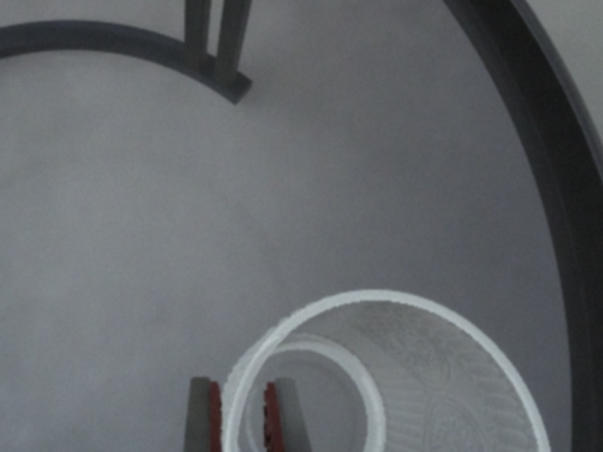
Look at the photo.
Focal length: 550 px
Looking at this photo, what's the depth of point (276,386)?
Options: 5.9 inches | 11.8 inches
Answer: 5.9 inches
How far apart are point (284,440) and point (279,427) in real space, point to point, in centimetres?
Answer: 0.4 centimetres
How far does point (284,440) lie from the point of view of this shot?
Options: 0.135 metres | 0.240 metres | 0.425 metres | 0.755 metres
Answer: 0.135 metres
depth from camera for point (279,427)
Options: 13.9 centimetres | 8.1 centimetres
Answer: 13.9 centimetres
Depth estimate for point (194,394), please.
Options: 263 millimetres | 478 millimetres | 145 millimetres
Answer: 145 millimetres
